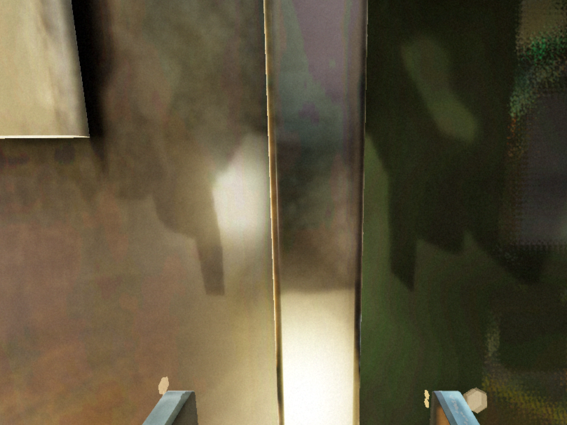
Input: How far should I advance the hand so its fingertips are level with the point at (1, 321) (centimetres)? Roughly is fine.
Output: 3
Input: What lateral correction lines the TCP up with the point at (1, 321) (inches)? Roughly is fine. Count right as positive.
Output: -5
